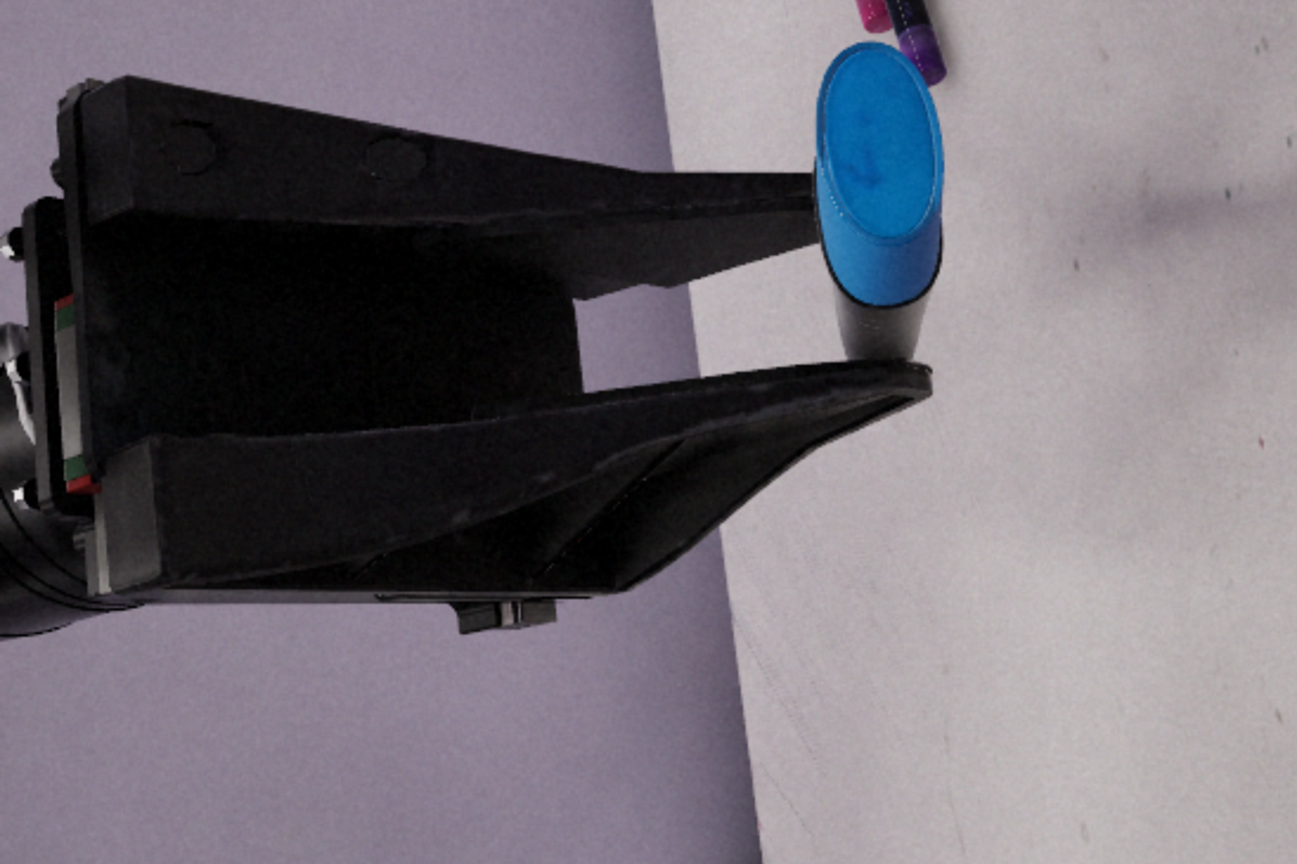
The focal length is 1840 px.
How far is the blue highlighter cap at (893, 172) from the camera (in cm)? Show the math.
True size ≈ 1.6 cm
Opposite edges: (817, 172), (944, 172)
Apparent size = 944 − 817 = 127 px
Depth = focal length × true size / apparent size = 1840 × 1.6 / 127 = 23.2 cm
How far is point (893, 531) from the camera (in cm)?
56.9
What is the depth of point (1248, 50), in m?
0.333
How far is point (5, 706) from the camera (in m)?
0.747
